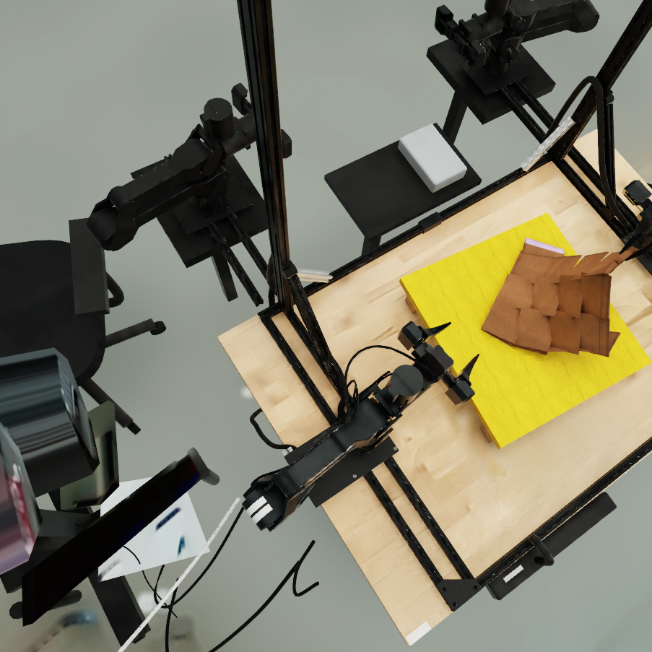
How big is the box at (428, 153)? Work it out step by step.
Actual size ≈ 17.5 cm
Edges: (412, 132), (451, 183)
Apparent size = √((451 - 412)² + (183 - 132)²) = 64 px
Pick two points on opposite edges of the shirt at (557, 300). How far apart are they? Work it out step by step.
Actual size ≈ 22.1 cm
Edges: (545, 355), (567, 256)
Apparent size = √((567 - 545)² + (355 - 256)²) = 101 px
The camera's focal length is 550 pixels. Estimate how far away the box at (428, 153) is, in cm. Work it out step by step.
Depth = focal length × actual size / apparent size = 550 × 17.5 / 64 = 150.4 cm
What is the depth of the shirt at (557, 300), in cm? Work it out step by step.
Depth = focal length × actual size / apparent size = 550 × 22.1 / 101 = 120.3 cm
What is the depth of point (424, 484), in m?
1.193
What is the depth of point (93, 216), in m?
1.143
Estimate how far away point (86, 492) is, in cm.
122.5
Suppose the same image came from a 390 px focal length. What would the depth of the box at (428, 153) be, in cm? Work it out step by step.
Depth = focal length × actual size / apparent size = 390 × 17.5 / 64 = 106.6 cm
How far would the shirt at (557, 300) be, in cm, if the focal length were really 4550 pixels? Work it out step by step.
Depth = focal length × actual size / apparent size = 4550 × 22.1 / 101 = 995.6 cm
